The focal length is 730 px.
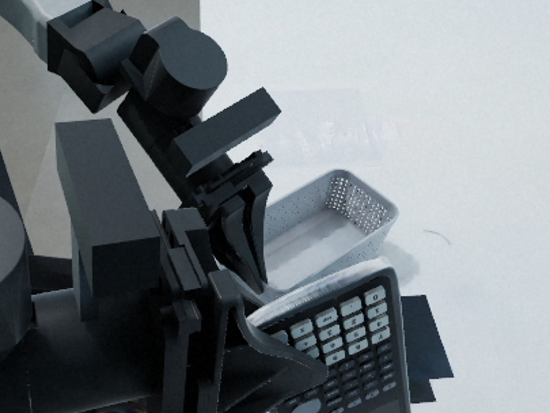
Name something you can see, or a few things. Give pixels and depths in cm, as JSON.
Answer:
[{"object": "calculator", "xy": [370, 382], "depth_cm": 44.4}]

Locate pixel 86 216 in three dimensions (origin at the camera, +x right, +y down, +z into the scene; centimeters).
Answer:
(-7.1, 0.4, 27.6)

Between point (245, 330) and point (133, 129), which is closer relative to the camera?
point (245, 330)

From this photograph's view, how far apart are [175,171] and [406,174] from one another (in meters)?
0.38

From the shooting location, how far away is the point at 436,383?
0.69 m

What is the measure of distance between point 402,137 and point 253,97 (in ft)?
1.41

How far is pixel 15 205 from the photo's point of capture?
122.1cm

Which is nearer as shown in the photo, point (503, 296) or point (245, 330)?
point (245, 330)

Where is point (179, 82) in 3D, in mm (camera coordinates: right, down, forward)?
(-73, -95, 560)

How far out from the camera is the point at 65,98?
7.860 feet

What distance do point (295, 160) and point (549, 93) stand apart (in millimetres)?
394

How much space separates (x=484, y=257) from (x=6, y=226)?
621 mm

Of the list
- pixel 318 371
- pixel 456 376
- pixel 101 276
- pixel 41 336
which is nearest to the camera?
pixel 101 276

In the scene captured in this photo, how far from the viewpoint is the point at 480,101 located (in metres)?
1.02

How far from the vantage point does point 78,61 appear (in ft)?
2.04

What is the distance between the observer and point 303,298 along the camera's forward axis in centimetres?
38.5

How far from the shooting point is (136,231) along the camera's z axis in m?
0.27

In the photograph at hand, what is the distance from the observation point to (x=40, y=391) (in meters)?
0.32
